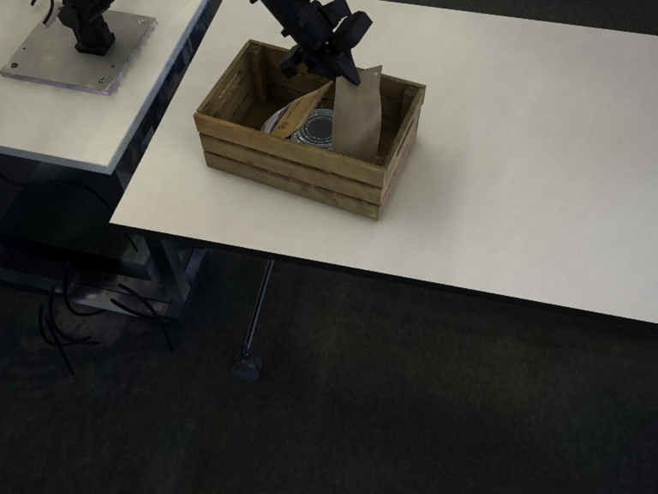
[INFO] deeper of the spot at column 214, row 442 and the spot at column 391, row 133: The spot at column 214, row 442
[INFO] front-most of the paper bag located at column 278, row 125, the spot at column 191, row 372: The paper bag located at column 278, row 125
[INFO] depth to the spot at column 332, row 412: 5.4 ft
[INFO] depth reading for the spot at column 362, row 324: 5.9 ft
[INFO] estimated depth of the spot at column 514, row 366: 5.6 ft
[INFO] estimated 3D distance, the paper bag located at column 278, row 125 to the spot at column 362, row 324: 2.8 ft
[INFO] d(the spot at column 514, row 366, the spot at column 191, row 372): 3.0 ft
